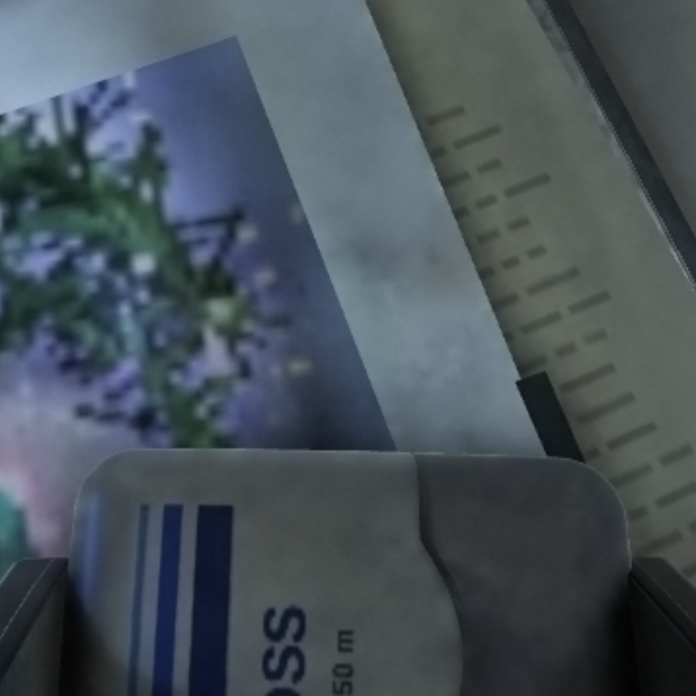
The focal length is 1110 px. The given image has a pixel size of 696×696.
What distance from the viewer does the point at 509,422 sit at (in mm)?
141

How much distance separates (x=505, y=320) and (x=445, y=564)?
59mm

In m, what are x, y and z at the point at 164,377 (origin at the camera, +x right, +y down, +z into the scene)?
(-0.023, 0.004, 0.139)

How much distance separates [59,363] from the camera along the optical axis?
13.9 cm

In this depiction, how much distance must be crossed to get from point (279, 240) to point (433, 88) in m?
0.037

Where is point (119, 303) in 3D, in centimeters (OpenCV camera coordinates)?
(-2.9, -0.6, 14.2)

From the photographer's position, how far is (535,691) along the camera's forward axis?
0.098 metres

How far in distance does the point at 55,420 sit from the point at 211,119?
0.046 meters

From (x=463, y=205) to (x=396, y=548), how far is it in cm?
7.0

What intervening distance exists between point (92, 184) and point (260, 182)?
0.022 metres

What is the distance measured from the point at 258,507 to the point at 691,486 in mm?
72

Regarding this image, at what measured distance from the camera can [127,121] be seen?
0.491ft

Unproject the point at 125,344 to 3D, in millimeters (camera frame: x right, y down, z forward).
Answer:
(-28, 0, 140)

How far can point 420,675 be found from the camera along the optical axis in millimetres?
98

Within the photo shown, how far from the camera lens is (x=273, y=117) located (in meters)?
0.152

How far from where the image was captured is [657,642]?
9.6cm

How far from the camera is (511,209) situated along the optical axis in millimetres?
161

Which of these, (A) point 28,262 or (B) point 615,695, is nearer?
(B) point 615,695

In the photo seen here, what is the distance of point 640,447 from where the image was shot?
0.498 feet
